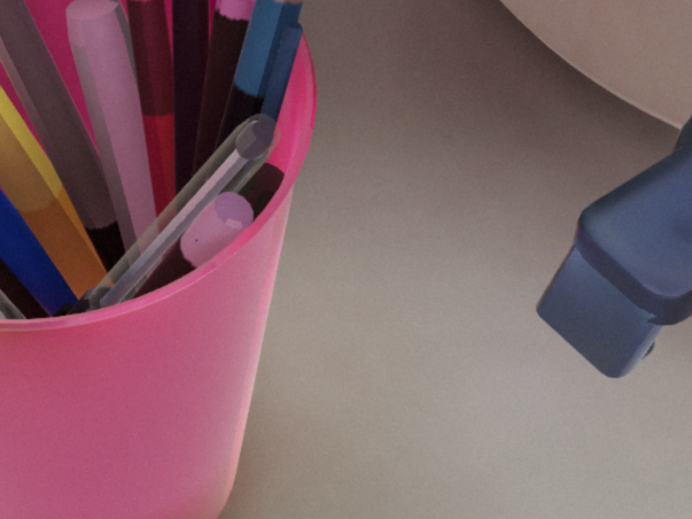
**Question:** Distance of the black phone holder at x=645, y=250 from the lens?
**Answer:** ~45.9 centimeters

**Question:** How far are the black phone holder at x=645, y=250 and the pink cup at x=0, y=423 from each other?
**Answer:** ~20.8 centimeters

**Question:** Work out how far the point at x=204, y=116 is from the camera's viewpoint.
**Answer:** ~65.3 centimeters

